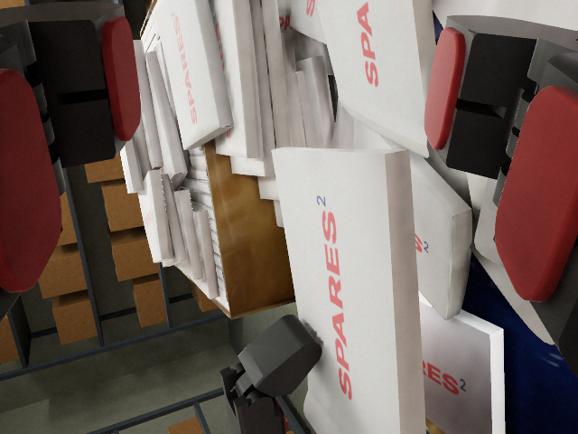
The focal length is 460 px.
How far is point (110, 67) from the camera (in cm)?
12.4
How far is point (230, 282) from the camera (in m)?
0.673
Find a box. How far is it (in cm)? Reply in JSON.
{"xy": [161, 96], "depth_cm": 69.8}
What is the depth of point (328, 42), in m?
0.427
